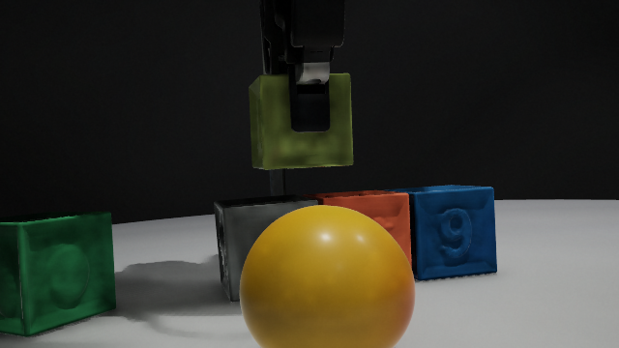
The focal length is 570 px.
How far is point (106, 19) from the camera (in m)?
1.01
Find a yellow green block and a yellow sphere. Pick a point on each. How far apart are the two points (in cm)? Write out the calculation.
Yellow green block: at (304, 146), depth ~ 32.8 cm
Yellow sphere: at (338, 301), depth ~ 17.6 cm
Offset in the image plane ~ 5.7 cm
Depth offset = 32.8 - 17.6 = 15.2 cm
Total distance = sqrt(offset in the image plane**2 + depth offset**2) = sqrt(5.7**2 + 15.2**2) = 16.2 cm
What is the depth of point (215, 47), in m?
1.09
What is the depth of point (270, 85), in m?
0.32
